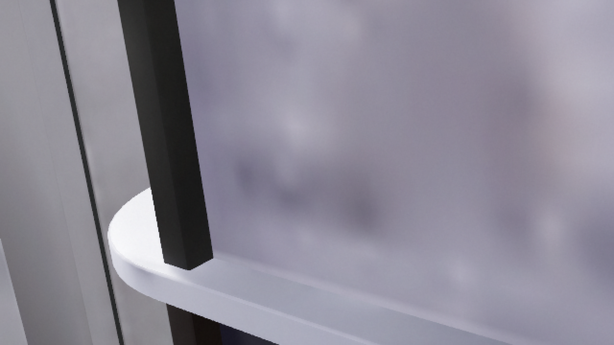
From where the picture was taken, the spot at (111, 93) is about 62.2 cm away.
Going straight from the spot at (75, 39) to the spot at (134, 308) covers 24.8 cm.
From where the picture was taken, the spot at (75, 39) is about 58.8 cm away.
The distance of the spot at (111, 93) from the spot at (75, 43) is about 5.4 cm.
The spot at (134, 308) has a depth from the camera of 66.9 cm.
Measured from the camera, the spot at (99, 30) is 60.5 cm away.
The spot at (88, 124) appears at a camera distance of 60.7 cm.
